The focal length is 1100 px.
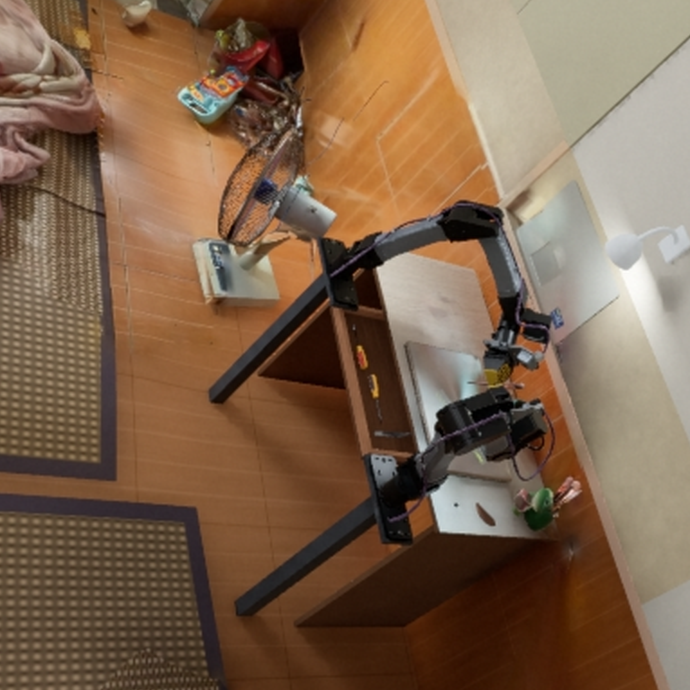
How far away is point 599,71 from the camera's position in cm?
285.6

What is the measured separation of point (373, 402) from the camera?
8.890 feet

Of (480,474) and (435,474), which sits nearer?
(435,474)

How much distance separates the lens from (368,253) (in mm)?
2684

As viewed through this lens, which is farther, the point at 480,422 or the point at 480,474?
the point at 480,474

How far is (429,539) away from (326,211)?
106.3 cm

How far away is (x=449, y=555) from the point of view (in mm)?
2744

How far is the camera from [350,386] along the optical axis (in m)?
2.676

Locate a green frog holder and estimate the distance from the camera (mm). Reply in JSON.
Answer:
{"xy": [537, 507], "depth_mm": 2664}

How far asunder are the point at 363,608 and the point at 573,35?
164.9cm

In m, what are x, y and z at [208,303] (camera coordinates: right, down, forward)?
(-0.422, -0.128, 3.396)

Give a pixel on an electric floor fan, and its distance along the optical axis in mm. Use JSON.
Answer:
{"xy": [244, 263], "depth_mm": 3486}

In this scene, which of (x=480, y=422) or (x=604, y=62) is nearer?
(x=480, y=422)

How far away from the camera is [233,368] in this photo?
10.253ft

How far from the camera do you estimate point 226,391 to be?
10.410ft

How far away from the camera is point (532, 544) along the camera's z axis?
9.181ft

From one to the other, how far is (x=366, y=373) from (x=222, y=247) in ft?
3.125

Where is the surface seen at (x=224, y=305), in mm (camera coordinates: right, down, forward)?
(-377, -124, 3439)

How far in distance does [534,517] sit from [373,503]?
0.458m
